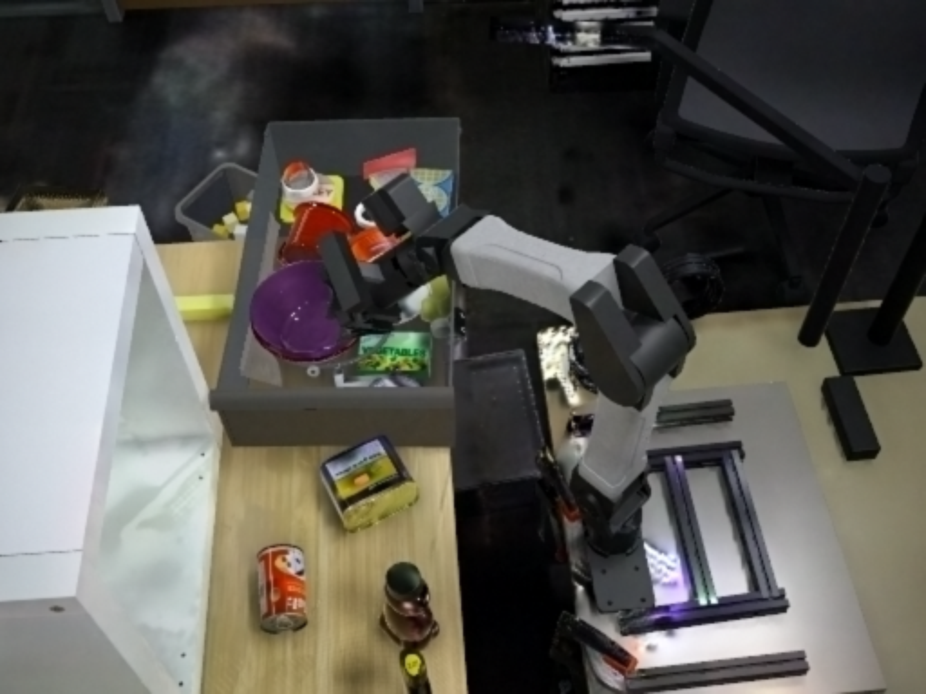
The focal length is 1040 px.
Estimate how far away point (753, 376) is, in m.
1.461
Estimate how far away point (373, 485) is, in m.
1.237
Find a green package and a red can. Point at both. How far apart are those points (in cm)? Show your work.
Green package: pixel (416, 346), depth ≈ 139.8 cm
Red can: pixel (277, 599), depth ≈ 116.1 cm
Offset across the image ≈ 31.9 cm
Depth offset = 139.8 - 116.1 = 23.7 cm
Straight-line distance = √(offset across the image² + depth offset²) = √(31.9² + 23.7²) = 39.7 cm
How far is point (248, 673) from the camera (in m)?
1.160
